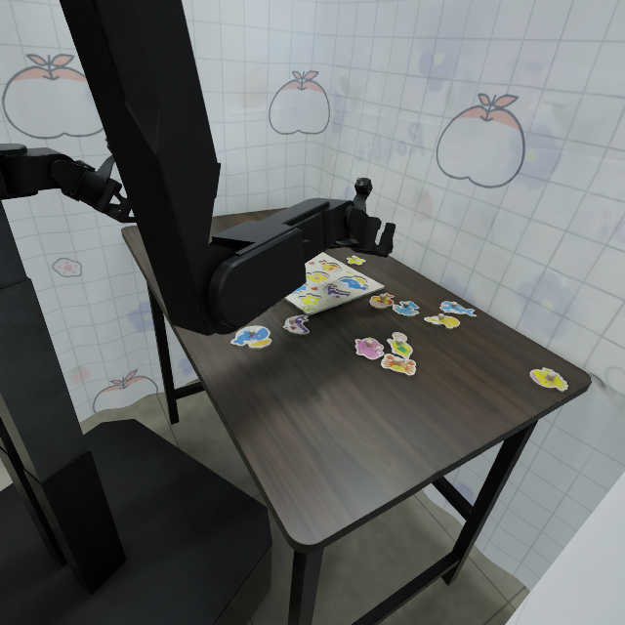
Along the camera's viewing axis, the spot at pixel (451,257) is 93.2 cm out.
Comparing the spot at pixel (434,203) with the spot at pixel (184,447), the object at greater depth is the spot at pixel (184,447).
From the spot at pixel (394,600) to the spot at pixel (232,586) it is 37.7 cm.
Depth-wise, the spot at pixel (7,59) exceeds the spot at pixel (624,108) by 22.1 cm.
The estimated depth of the spot at pixel (394,600) from the camera is 93.3 cm.
From the look of it, the spot at pixel (232,586) is 83.0 cm from the camera.
The spot at pixel (451,257) and the spot at pixel (184,447) sit about 108.2 cm from each other.
The distance from the spot at pixel (624,108) to the spot at pixel (434,203) is 38.5 cm.
